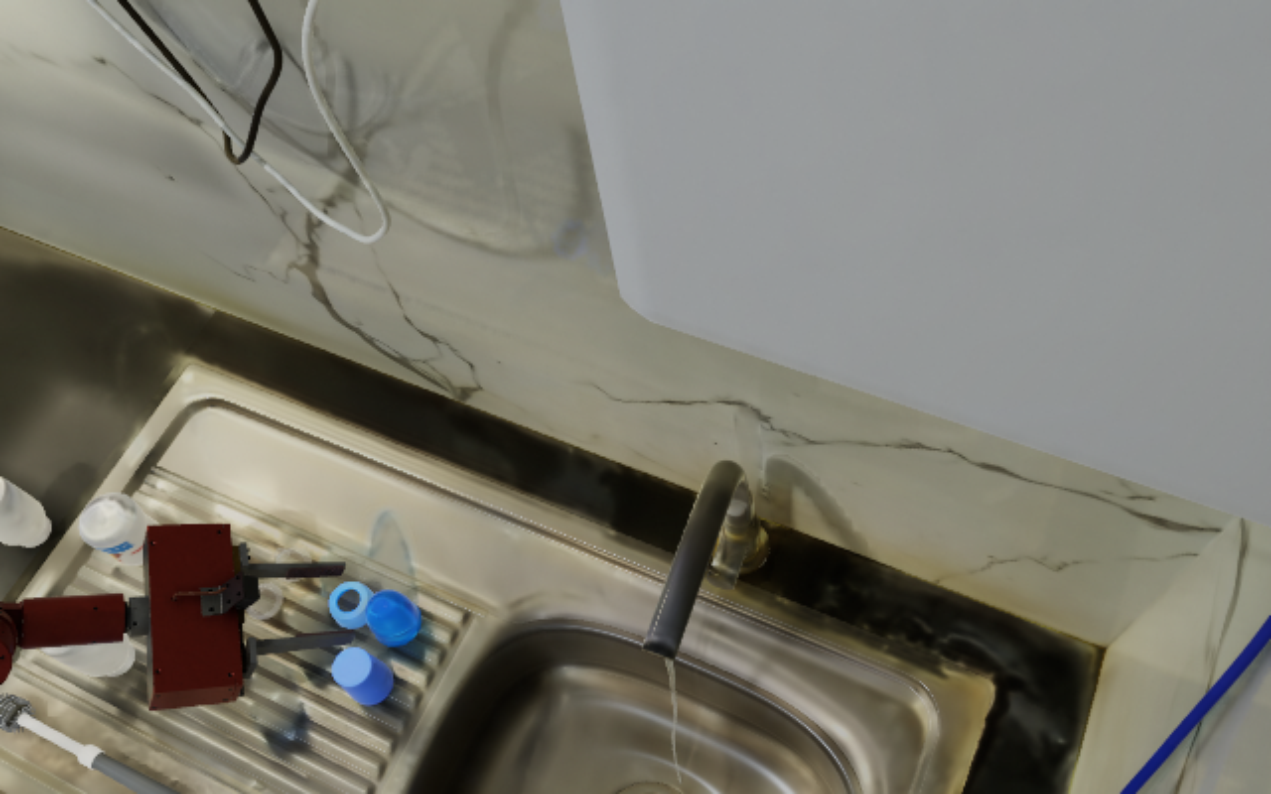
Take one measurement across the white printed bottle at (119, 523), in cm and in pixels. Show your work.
Real size ≈ 5.5 cm
Edges: (104, 551), (133, 500)
Size in pixels = √((133 − 104)² + (551 − 500)²) = 59 px
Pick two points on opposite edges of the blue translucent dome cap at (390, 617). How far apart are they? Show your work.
Real size ≈ 4.5 cm
Edges: (375, 633), (410, 599)
Size in pixels = √((410 − 375)² + (633 − 599)²) = 49 px
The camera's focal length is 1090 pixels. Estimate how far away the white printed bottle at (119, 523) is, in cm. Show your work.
Distance = focal length × real size / size in pixels = 1090 × 5.5 / 59 = 101.6 cm
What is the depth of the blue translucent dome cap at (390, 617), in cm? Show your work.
Distance = focal length × real size / size in pixels = 1090 × 4.5 / 49 = 100.1 cm
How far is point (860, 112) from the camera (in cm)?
34.5
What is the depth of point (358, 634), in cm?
107.9
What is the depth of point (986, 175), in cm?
34.4
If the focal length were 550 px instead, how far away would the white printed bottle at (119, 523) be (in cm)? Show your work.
Distance = focal length × real size / size in pixels = 550 × 5.5 / 59 = 51.3 cm
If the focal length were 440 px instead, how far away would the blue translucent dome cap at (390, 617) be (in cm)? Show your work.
Distance = focal length × real size / size in pixels = 440 × 4.5 / 49 = 40.4 cm
